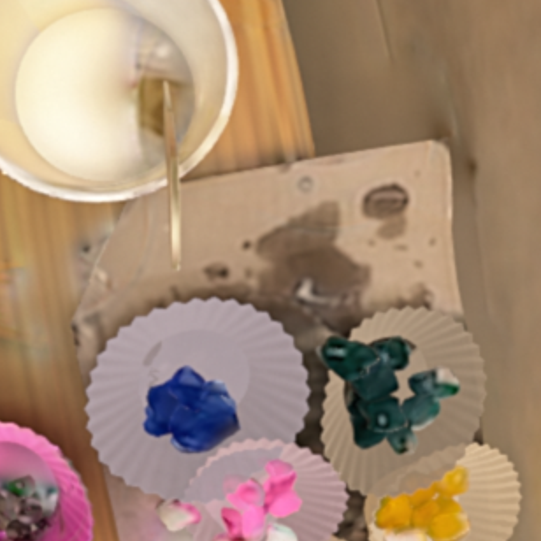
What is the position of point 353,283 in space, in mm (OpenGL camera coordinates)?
(37, -6, -292)

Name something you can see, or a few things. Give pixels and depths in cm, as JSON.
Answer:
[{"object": "white paper cup", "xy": [109, 21], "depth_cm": 22.2}]

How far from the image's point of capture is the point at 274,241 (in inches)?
11.05

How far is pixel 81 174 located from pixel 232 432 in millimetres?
122

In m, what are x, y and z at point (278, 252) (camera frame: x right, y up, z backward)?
(0.003, 0.008, -0.282)

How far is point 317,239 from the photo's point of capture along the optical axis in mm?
286

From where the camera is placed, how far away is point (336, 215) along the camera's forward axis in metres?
0.287

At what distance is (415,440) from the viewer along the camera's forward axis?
0.932ft

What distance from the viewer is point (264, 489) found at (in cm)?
27.8

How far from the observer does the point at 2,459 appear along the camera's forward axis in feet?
0.857

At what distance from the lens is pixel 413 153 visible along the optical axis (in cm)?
29.4

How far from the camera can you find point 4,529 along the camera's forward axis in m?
0.260

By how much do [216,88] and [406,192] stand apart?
0.127 m

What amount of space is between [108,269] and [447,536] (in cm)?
19.6
